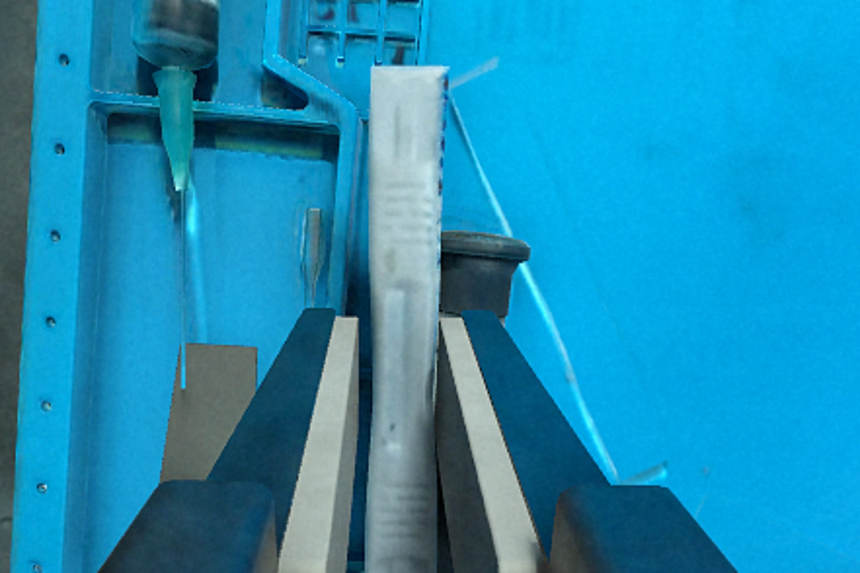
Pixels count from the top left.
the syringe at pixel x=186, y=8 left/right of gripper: left
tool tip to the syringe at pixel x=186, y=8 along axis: 0.03 meters
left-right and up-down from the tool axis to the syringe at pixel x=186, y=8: 0.03 meters left and 0.05 meters up
